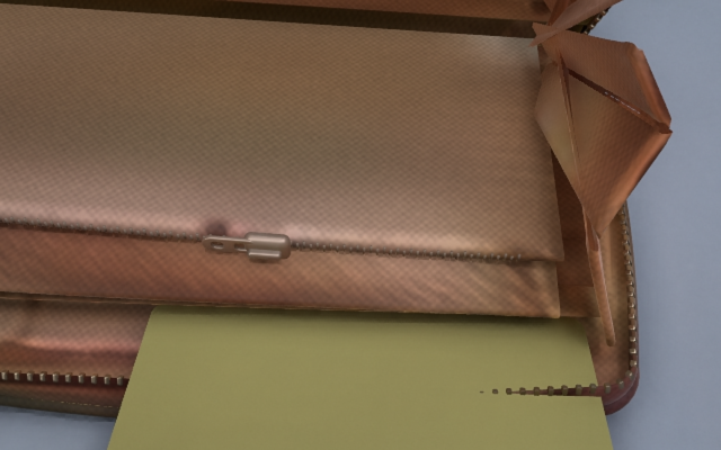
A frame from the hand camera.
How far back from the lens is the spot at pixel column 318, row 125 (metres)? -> Roughly 0.148m from the viewpoint.
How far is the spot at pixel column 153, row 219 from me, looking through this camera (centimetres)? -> Around 13.1cm.
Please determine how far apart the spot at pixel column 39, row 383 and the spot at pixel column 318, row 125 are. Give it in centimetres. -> My estimate is 7.6cm.
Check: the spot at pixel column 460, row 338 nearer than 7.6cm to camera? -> no
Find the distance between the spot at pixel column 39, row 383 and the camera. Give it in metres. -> Close to 0.128m.
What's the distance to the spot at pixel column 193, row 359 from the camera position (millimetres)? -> Maybe 127mm.
